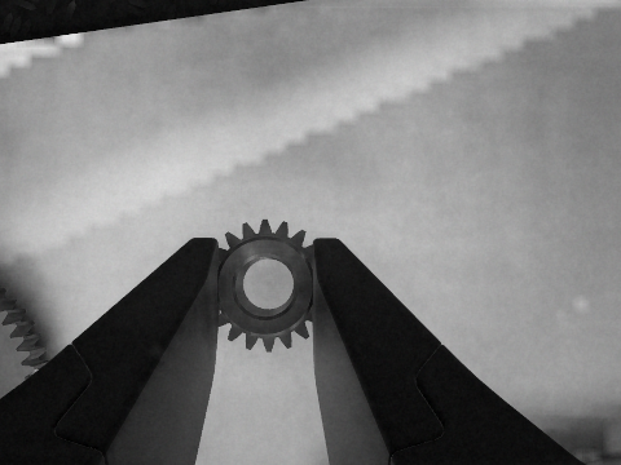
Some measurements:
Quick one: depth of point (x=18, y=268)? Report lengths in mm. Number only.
147
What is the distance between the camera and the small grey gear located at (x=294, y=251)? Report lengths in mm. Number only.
103
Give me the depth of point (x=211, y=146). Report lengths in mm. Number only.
150
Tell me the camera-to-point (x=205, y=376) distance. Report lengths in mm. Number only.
93
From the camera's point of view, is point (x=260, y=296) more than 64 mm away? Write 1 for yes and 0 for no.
1
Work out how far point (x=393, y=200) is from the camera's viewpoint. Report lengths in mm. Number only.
151
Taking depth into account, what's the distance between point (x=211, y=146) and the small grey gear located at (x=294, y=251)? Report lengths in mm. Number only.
55
